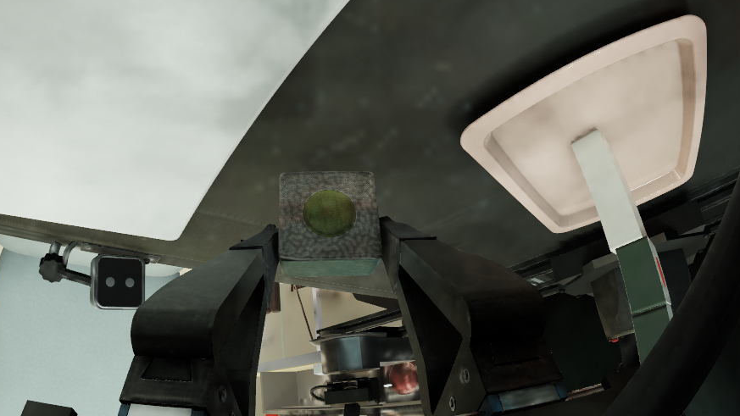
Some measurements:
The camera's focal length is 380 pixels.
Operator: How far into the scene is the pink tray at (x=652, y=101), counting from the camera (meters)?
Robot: 0.150 m.
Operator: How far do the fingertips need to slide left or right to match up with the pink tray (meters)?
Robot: Right by 0.190 m.
